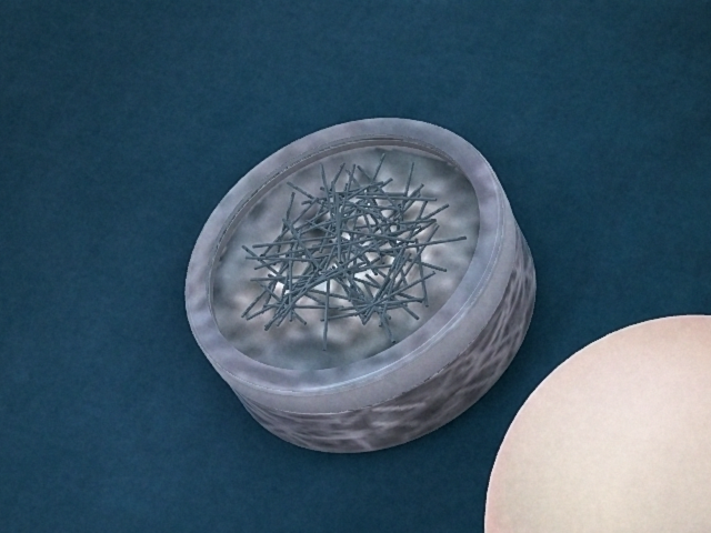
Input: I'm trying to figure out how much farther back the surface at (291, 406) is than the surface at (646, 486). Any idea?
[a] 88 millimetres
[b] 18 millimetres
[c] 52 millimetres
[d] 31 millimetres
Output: a
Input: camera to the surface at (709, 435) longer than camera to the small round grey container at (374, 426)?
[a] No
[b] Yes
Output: a
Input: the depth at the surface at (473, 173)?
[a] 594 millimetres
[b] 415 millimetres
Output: b
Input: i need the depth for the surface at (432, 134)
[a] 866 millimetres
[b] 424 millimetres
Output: b
